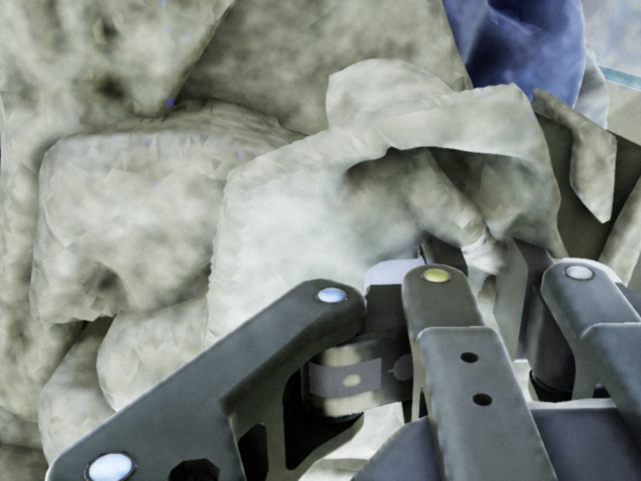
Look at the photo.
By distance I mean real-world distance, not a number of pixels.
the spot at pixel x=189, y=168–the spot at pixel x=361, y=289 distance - 5.6 cm
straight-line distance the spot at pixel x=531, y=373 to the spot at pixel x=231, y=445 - 7.0 cm
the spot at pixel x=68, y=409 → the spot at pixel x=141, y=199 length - 6.9 cm
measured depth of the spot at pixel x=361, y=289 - 15.4 cm
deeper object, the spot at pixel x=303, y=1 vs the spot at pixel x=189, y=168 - The spot at pixel x=303, y=1
